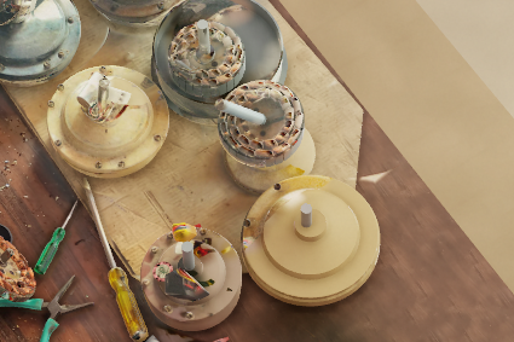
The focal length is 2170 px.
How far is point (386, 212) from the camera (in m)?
3.17
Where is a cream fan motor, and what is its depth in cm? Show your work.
Pixel: (324, 230)
Endpoints: (240, 240), (379, 240)
Span in the image = 379 - 240 = 139 px
Actual span: about 19.8 cm
Distance from the camera = focal length * actual span / span in the image = 2170 * 19.8 / 139 = 309.1 cm
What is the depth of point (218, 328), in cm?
309.9
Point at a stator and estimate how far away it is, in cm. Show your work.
Pixel: (213, 71)
Endpoints: (168, 58), (245, 58)
Span in the image = 245 - 168 = 77 px
Actual span: about 11.5 cm
Distance from the camera = focal length * actual span / span in the image = 2170 * 11.5 / 77 = 324.1 cm
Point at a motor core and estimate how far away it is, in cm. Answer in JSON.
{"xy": [6, 278], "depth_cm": 304.6}
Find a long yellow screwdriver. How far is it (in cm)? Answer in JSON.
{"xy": [126, 305], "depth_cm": 309.0}
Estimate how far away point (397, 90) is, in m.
4.14
